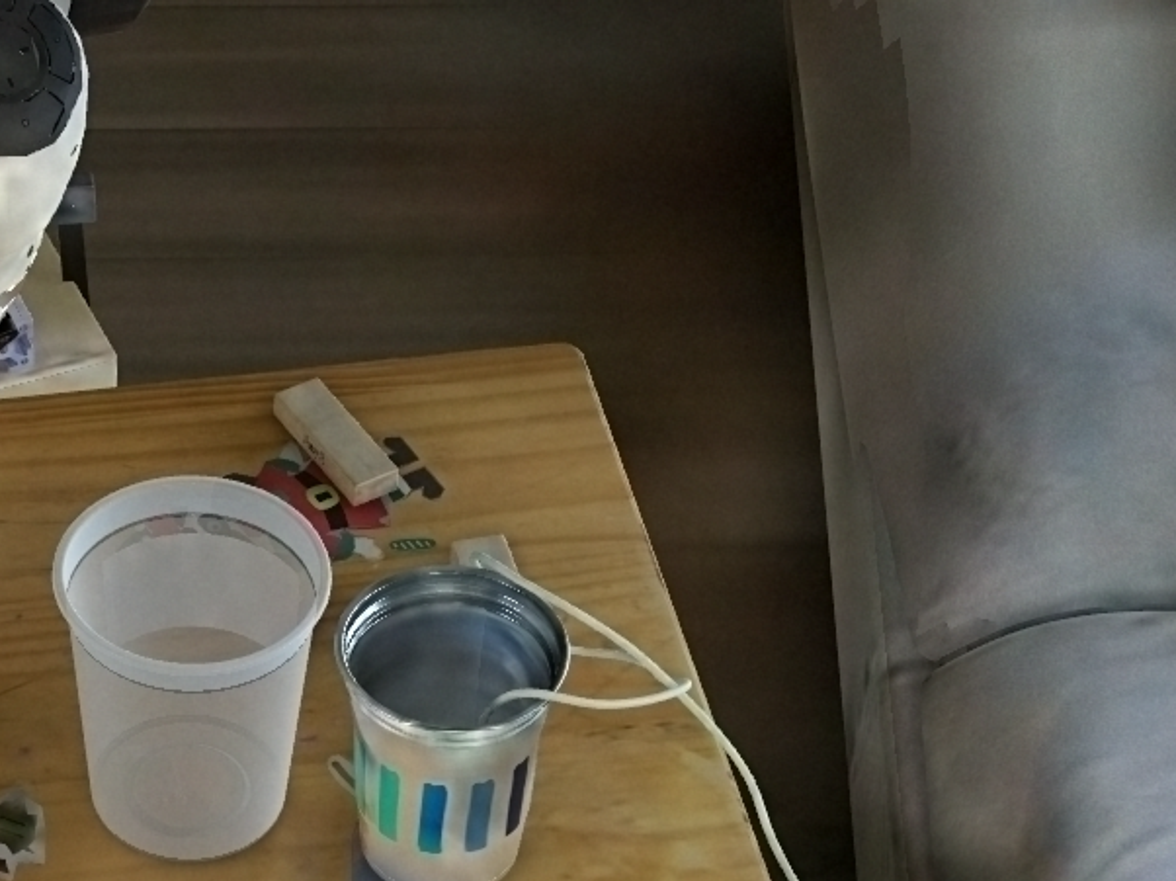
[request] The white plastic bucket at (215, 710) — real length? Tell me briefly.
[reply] Around 0.17 m long.
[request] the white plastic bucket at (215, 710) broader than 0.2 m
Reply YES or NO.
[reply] NO
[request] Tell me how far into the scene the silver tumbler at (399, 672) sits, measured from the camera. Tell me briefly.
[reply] Around 1.70 m.
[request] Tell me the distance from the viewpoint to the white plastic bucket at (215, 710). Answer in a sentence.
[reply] Its depth is about 1.64 m.
